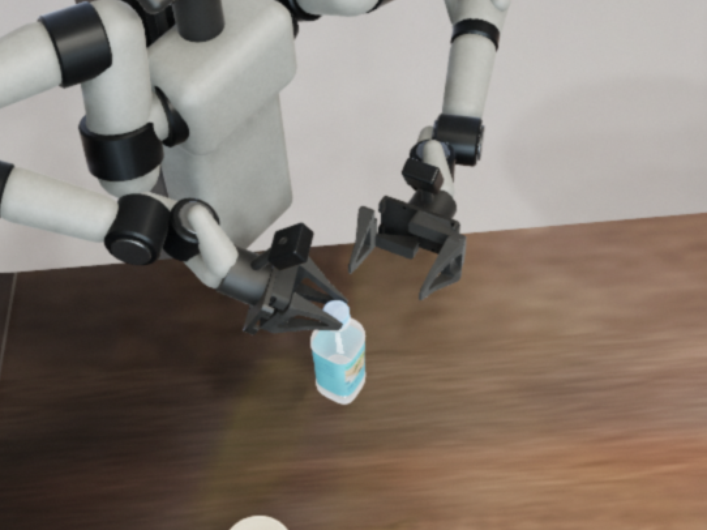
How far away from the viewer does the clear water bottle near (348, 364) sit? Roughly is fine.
5 feet
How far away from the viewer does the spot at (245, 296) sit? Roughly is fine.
5 feet
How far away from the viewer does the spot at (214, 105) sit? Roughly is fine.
5 feet
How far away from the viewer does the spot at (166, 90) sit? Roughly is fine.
5 feet
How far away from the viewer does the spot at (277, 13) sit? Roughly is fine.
6 feet
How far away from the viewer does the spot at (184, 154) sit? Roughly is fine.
6 feet
